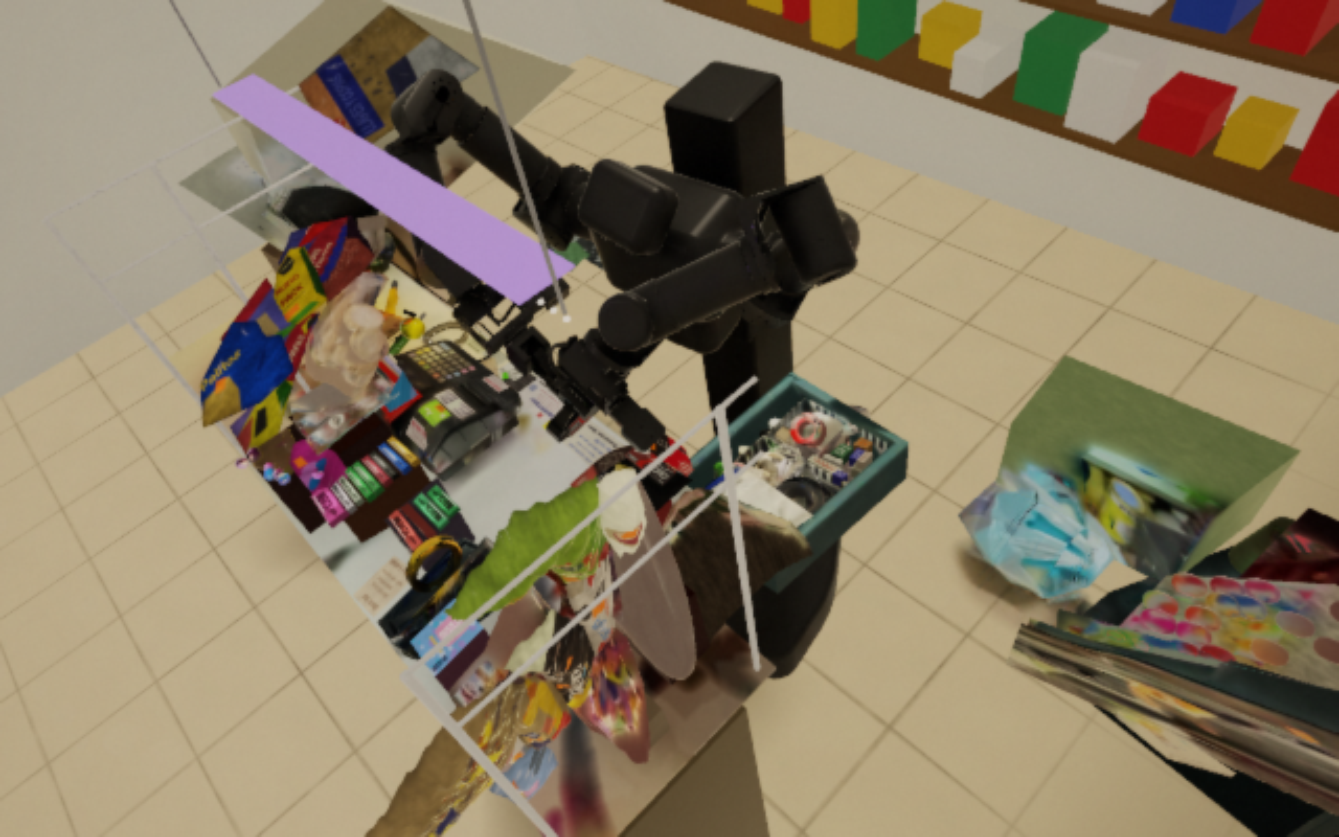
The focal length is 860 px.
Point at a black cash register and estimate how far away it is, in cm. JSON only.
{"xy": [461, 400], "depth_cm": 158.6}
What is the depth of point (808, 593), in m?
2.258
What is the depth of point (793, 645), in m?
2.178
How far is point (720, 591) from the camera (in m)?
1.330
